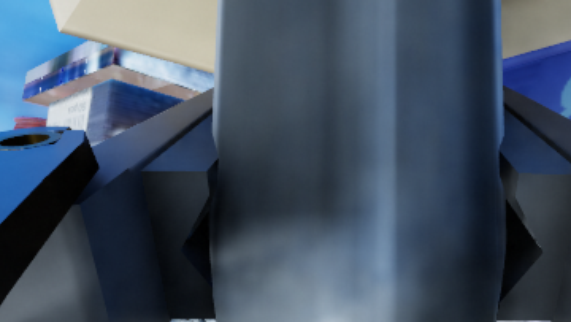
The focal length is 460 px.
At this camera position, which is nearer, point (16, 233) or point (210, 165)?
point (16, 233)

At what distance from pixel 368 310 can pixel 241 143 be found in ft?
0.079

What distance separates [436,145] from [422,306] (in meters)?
0.018

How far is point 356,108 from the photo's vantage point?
0.051 m

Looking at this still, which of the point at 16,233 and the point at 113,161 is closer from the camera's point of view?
the point at 16,233

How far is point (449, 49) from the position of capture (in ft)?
0.174

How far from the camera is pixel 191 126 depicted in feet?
0.238

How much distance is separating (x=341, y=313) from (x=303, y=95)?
2.4 cm

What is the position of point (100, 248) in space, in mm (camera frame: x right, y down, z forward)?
(-17, 9, 49)

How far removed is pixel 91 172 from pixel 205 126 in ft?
0.088

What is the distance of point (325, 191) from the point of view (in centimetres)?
5.0

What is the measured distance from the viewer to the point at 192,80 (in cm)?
38.4

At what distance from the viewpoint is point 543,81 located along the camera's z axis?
0.710 ft

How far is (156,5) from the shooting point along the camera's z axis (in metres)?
0.185

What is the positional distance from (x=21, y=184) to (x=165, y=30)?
0.603 feet

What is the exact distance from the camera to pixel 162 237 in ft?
0.195

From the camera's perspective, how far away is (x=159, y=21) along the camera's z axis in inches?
7.89

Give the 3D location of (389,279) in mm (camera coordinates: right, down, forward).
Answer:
(11, 13, 48)

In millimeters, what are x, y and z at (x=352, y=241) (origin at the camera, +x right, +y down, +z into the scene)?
(7, 9, 49)

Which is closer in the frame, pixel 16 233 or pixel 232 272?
pixel 16 233
